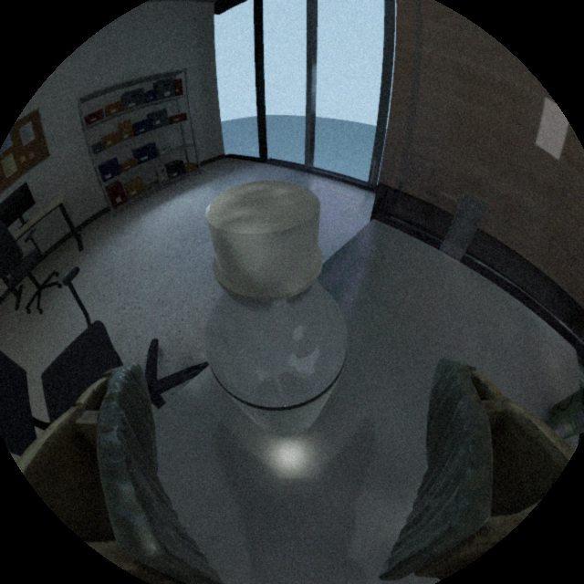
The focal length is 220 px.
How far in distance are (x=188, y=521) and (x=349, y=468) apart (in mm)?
162

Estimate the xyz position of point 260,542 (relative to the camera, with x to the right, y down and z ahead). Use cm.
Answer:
(-2.7, 21.8, 10.4)

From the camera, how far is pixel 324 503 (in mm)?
133

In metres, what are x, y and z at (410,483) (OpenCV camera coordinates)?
(0.113, 0.182, 0.136)

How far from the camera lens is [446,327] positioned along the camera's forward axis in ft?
0.837

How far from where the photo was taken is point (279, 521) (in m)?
0.121

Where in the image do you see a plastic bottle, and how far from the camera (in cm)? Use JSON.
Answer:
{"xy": [289, 355], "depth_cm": 6.9}

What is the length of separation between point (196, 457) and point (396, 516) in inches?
7.80

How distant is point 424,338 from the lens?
245 millimetres

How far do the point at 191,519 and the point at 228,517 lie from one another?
0.124ft

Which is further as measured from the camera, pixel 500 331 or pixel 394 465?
pixel 500 331

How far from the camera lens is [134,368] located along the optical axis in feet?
0.226

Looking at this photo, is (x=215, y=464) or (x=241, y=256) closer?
(x=241, y=256)

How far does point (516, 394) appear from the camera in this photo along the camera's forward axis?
0.565ft

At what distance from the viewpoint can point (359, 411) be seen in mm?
193

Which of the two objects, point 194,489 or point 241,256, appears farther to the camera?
point 194,489

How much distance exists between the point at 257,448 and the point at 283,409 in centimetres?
13.7

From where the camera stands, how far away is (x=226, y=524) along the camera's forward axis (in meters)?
0.115
